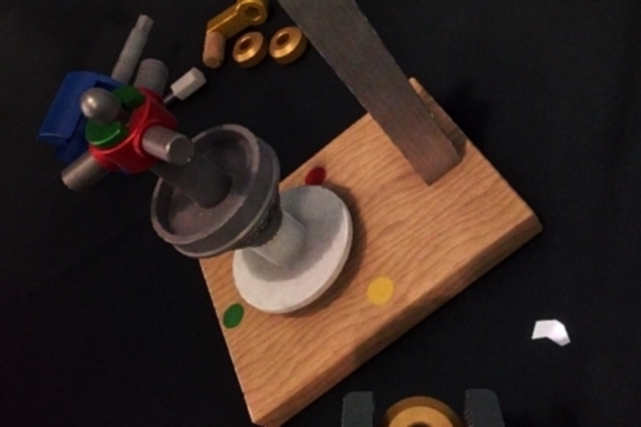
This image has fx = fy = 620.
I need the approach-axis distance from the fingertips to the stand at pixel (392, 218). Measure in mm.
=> 129 mm
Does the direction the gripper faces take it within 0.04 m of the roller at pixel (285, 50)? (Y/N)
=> N
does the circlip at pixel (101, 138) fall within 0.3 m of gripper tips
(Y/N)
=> Y
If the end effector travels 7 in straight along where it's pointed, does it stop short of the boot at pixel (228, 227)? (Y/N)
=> N
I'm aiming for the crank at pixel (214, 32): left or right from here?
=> left
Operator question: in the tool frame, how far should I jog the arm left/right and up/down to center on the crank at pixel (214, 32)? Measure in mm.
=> 129 mm left; 70 mm up
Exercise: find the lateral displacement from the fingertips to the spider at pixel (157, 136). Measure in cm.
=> 8.2 cm left
